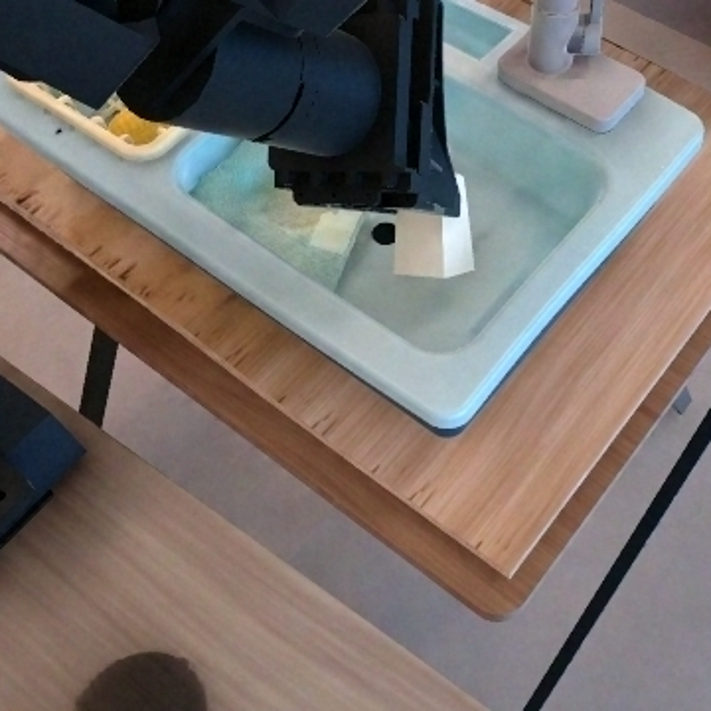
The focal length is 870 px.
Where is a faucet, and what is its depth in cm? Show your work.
Pixel: (583, 34)
Edge pixels: (529, 37), (599, 37)
Size in the image = 599 - 529 = 70 px
Physical size ≈ 4.2 cm
Distance from the camera = focal length × physical size / size in the image = 870 × 4.2 / 70 = 52.2 cm
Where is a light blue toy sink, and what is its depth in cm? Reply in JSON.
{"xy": [563, 162], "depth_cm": 53.5}
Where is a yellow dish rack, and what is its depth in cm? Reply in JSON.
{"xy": [127, 145], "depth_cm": 51.2}
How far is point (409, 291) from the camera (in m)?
0.54
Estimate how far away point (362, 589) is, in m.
1.17
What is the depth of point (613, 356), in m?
0.54
